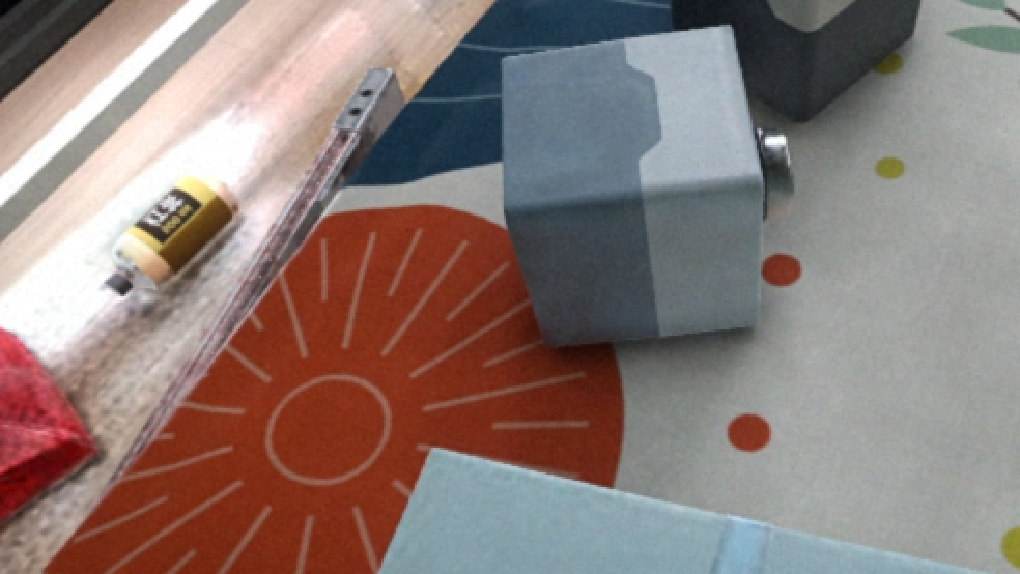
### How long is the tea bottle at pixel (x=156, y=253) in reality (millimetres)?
About 219 millimetres.

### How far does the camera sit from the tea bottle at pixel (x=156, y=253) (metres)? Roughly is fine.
About 1.28 metres.

